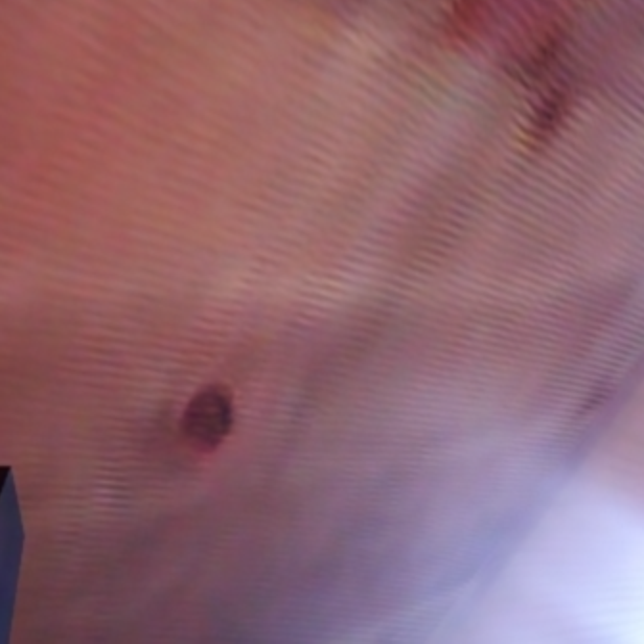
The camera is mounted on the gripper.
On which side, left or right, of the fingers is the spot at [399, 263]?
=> right
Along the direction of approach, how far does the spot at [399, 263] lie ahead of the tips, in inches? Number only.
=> 4.3
